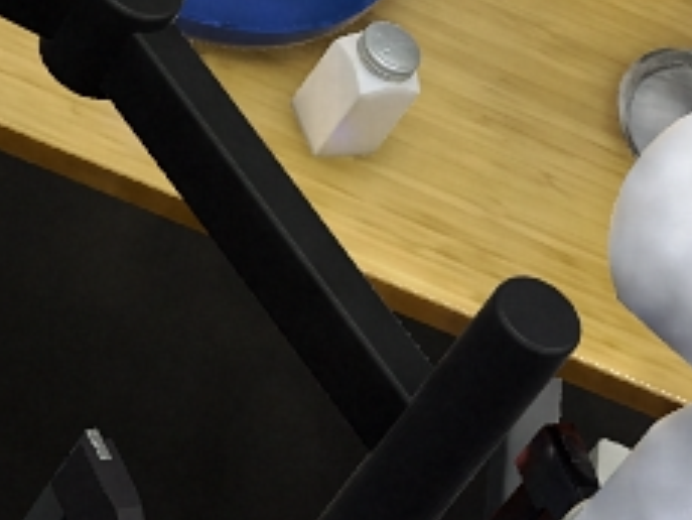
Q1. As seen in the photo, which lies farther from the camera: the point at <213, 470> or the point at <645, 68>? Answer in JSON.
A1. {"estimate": "point at <213, 470>"}

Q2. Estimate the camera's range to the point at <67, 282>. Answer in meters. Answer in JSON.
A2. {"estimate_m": 3.29}

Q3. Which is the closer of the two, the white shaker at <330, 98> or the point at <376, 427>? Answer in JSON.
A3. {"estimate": "point at <376, 427>"}

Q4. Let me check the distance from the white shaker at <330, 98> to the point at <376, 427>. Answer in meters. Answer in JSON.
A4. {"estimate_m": 0.55}

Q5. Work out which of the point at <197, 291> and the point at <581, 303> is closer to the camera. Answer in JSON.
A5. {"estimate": "point at <581, 303>"}

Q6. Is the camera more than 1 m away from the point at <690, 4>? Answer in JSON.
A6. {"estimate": true}

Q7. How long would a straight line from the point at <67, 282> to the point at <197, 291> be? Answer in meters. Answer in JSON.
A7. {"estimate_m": 0.10}

